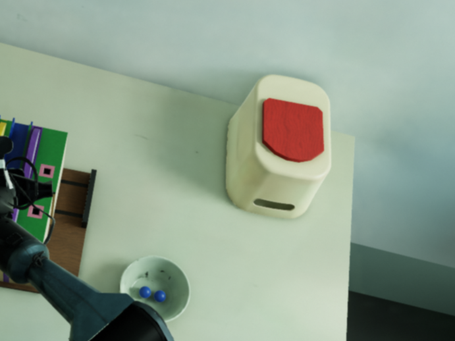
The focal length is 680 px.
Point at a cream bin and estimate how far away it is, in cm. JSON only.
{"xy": [264, 179], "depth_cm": 125.9}
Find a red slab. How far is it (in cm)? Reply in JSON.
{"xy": [294, 120], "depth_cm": 127.6}
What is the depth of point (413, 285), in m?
2.087
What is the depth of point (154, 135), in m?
1.390
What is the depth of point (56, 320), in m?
1.186
